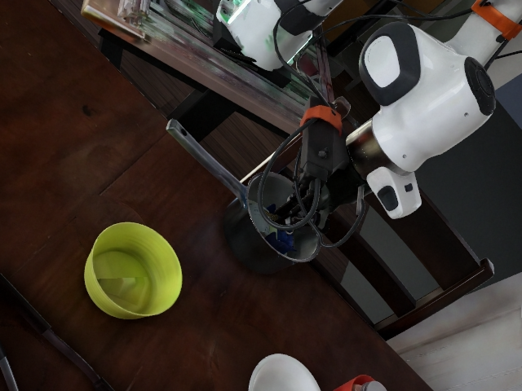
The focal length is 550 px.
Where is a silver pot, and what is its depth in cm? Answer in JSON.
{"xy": [250, 240], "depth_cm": 78.6}
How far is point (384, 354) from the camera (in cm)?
95.7
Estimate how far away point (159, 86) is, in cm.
210.9
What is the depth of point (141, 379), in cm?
63.2
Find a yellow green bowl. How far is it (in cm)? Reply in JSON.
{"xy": [145, 271], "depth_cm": 70.5}
